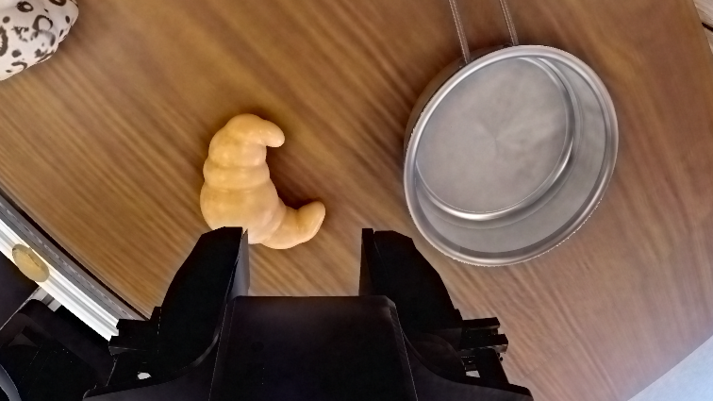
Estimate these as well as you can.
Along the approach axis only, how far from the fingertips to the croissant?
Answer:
Estimated 47 millimeters.
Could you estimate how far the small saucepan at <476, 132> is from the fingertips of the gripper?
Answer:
It measures 104 millimeters.
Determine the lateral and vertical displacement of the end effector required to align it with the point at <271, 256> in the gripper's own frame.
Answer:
The gripper should go 17 millimeters left and 49 millimeters down.
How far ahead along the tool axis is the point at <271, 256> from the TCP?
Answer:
About 69 millimeters along the axis.
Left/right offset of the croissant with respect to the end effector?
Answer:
That's 28 millimeters left.
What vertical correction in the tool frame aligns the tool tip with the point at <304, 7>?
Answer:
Roughly 71 millimeters up.
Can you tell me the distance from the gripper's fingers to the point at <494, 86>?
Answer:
roughly 114 millimeters
